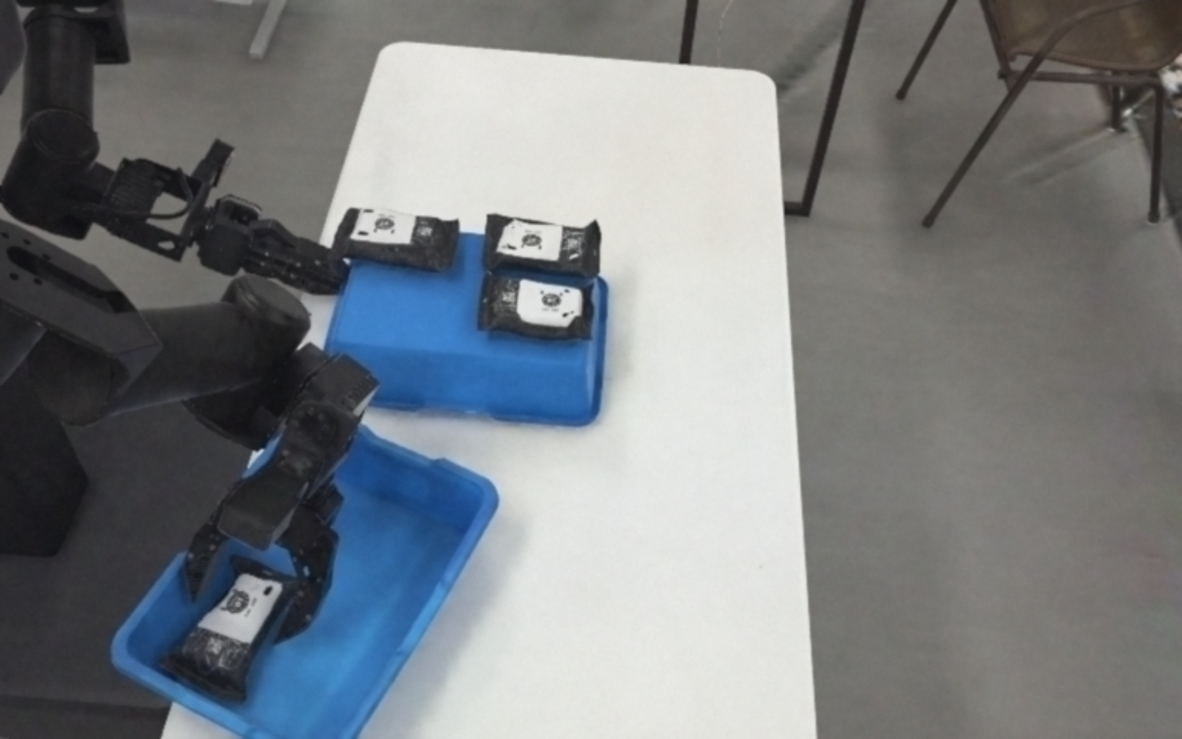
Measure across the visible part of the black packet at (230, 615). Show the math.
Physical size ≈ 13.4 cm
Opposite edges: (198, 686), (257, 560)
Size in the image = √((257 - 198)² + (686 - 560)²) = 139 px
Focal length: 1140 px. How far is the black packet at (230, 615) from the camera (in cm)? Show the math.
Distance = focal length · physical size / size in the image = 1140 · 13.4 / 139 = 109.9 cm
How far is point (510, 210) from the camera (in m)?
1.502
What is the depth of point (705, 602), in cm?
114.3
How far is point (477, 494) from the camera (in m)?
1.132
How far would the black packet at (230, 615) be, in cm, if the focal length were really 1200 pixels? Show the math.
Distance = focal length · physical size / size in the image = 1200 · 13.4 / 139 = 115.7 cm
